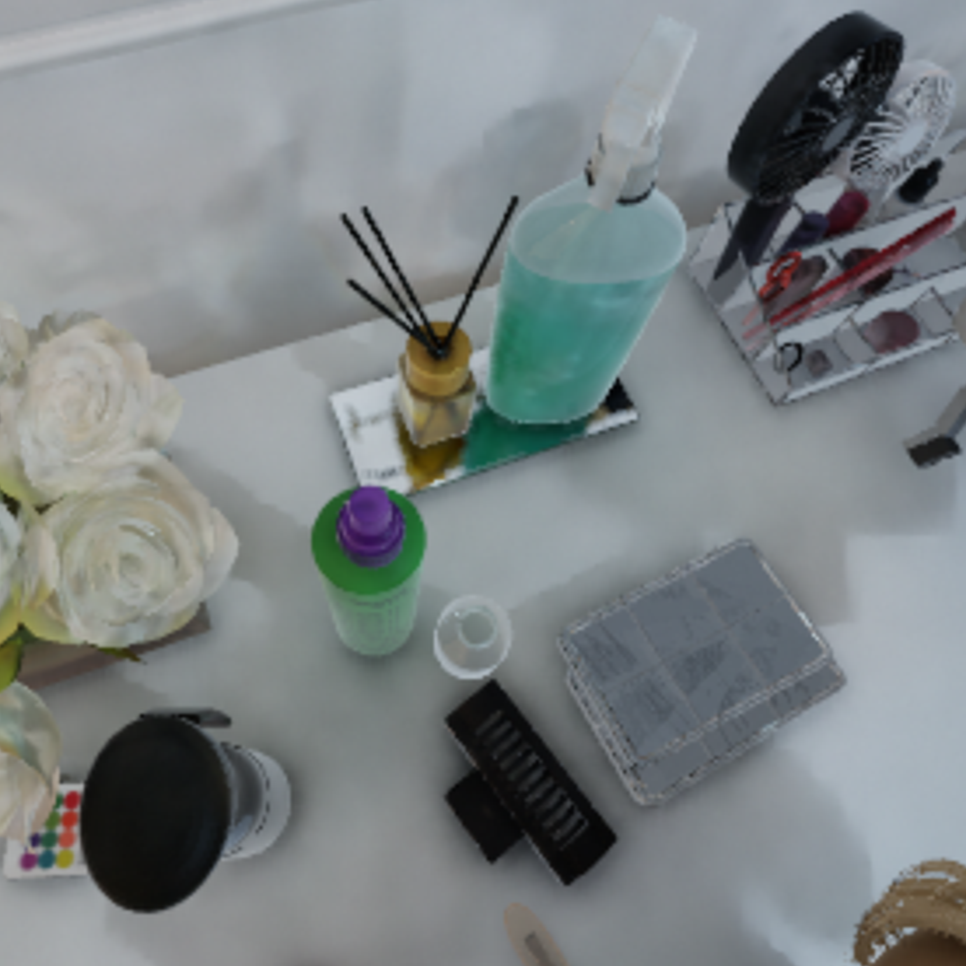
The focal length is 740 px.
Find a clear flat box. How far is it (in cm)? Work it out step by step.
Location: (719, 610)
Edge pixels: (591, 705), (789, 591)
Span in the image = sqrt((789 - 591)**2 + (705 - 591)**2) = 228 px
Real span ~ 12.8 cm
Distance from the camera = focal length * real span / span in the image = 740 * 12.8 / 228 = 41.5 cm
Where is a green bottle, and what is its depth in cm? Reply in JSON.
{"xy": [369, 624], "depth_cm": 34.2}
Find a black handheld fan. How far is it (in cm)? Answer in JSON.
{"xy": [782, 117], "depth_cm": 36.9}
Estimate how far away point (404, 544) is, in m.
0.29
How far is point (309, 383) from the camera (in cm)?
50.1
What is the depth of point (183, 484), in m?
0.30
